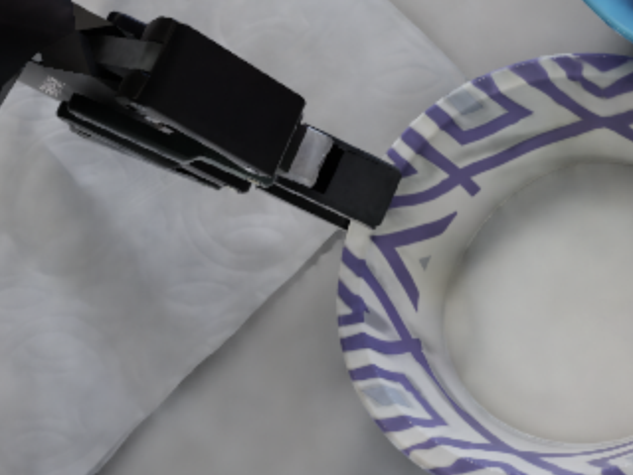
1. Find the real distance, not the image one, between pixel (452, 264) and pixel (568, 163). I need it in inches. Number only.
2.1
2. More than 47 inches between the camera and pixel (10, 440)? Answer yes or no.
no
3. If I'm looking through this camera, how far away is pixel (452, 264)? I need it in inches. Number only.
27.3
